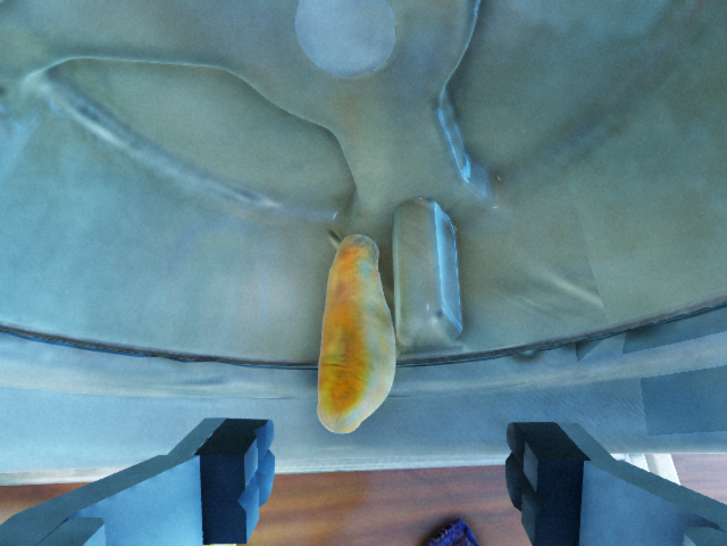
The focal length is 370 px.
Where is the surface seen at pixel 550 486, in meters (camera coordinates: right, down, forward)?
(0.035, 0.039, 0.066)

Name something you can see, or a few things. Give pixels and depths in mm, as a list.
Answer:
- elongated toy food [347, 391]: 142 mm

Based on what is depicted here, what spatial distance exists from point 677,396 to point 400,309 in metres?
0.105

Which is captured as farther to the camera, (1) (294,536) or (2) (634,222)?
(1) (294,536)

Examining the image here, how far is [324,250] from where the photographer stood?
7.95 inches

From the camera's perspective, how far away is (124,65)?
0.135 meters

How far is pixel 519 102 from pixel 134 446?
8.12 inches

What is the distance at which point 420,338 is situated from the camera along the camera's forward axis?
0.169 m

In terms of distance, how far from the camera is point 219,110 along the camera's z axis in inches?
5.97

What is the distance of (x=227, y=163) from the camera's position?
0.585 ft

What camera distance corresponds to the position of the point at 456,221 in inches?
7.43

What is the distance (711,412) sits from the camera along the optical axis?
0.369 ft

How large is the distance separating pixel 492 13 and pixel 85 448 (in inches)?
8.19

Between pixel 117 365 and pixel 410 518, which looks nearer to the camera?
pixel 117 365

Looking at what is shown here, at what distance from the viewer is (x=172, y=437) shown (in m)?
0.160

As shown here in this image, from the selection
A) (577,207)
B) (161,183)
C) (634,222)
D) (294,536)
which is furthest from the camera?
(294,536)

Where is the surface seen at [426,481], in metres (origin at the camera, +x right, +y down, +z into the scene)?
(0.045, 0.147, 0.258)

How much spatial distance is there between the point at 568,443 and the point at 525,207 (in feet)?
0.411
